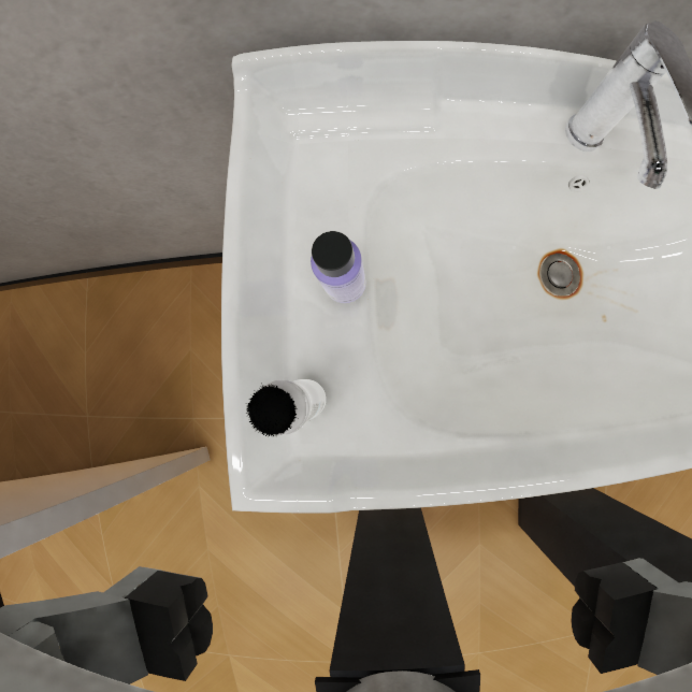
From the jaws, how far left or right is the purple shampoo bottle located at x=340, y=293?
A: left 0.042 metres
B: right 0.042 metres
A: left 0.042 metres
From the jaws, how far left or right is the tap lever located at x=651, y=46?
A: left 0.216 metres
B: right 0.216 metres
B: right 0.216 metres
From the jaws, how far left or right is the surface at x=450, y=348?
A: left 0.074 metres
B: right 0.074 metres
B: right 0.074 metres
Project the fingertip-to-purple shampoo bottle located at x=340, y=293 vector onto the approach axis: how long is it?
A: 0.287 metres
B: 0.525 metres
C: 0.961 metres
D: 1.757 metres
A: 0.287 metres
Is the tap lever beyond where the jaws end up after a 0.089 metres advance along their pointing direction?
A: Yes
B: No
A: Yes
